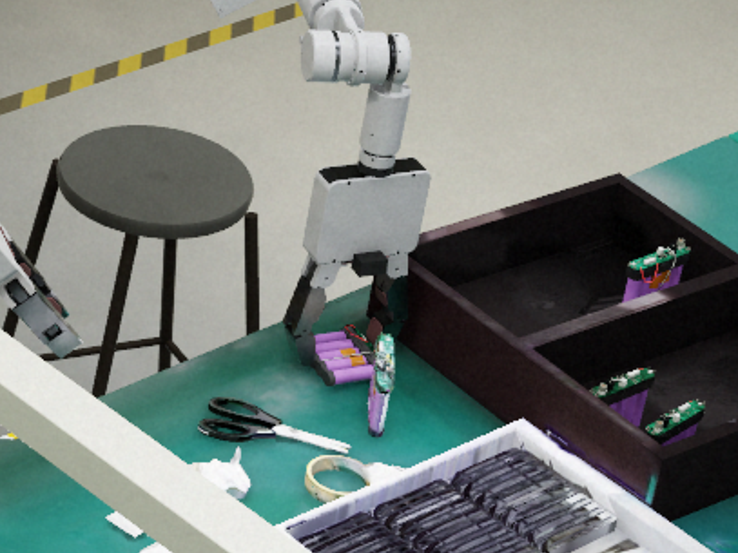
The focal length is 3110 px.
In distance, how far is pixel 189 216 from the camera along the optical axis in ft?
15.601

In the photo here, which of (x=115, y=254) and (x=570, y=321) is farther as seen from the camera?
(x=115, y=254)

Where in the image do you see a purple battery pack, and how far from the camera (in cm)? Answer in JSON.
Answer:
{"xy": [381, 390], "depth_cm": 401.5}

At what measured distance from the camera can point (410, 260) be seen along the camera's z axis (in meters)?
4.228

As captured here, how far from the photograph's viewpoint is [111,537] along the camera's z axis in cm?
378.7

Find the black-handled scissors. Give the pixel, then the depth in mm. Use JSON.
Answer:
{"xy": [325, 443], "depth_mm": 4018}

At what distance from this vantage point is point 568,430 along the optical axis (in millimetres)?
4035

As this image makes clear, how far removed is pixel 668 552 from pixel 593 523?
3.88 inches

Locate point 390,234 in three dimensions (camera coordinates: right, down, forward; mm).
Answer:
(29, -55, 4095)

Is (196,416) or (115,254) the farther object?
(115,254)

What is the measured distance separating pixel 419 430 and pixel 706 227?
77.4 cm

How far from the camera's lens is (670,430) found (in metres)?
3.991

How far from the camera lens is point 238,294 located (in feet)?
18.816

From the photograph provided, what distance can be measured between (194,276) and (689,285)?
1.667 meters

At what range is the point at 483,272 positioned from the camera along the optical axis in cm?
439.7

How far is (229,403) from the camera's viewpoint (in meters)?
4.065

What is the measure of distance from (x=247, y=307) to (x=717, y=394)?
3.141 ft

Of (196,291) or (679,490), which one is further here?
(196,291)

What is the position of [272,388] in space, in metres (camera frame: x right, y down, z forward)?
(-0.127, 0.149, 4.118)
